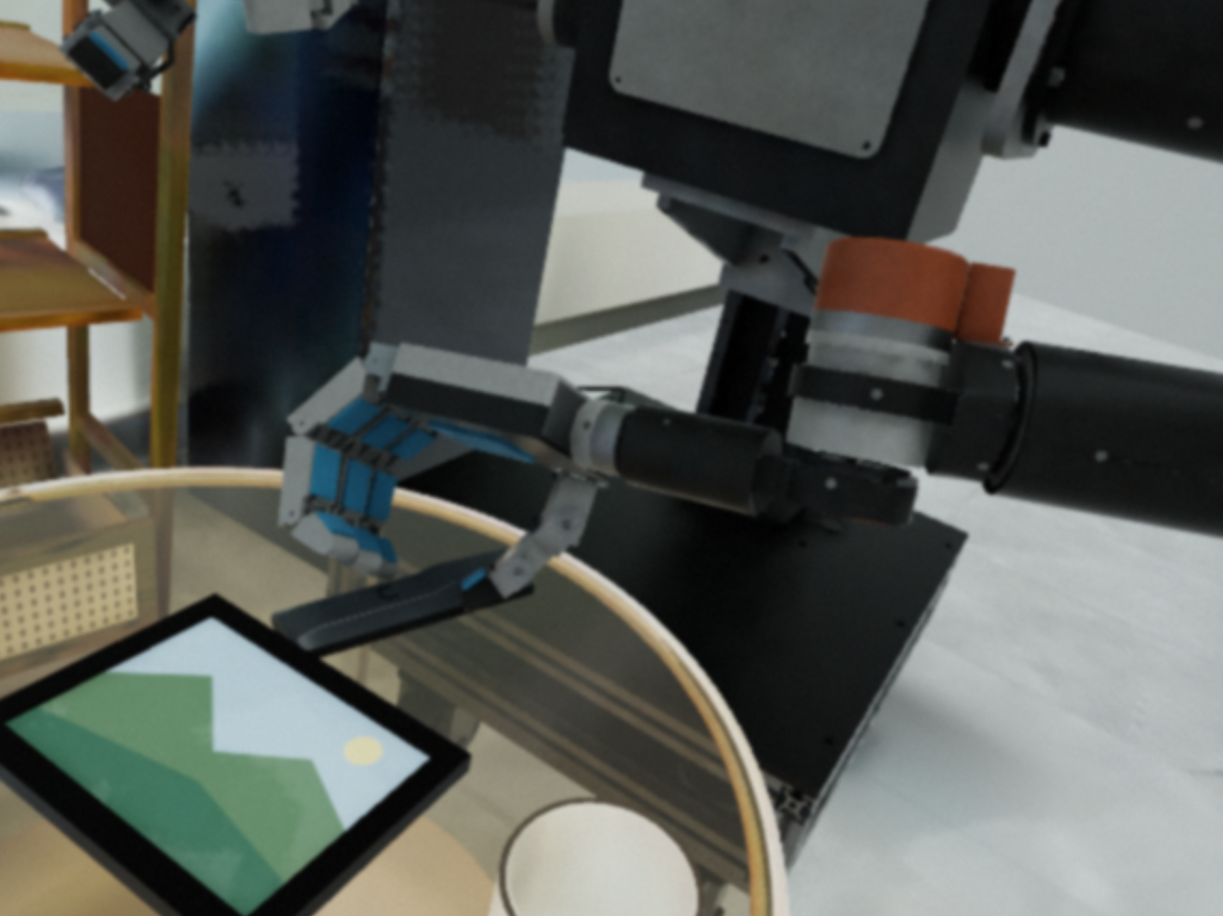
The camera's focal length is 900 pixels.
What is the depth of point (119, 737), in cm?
45.4
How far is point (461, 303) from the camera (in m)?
1.305
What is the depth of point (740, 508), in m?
0.470
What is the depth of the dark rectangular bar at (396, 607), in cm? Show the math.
Actual size ~ 3.7 cm
Opposite edges: (388, 581), (404, 632)
Size in the image = sqrt((404 - 388)**2 + (632 - 581)**2) = 53 px
Distance = focal length * actual size / size in the image = 900 * 3.7 / 53 = 62.8 cm
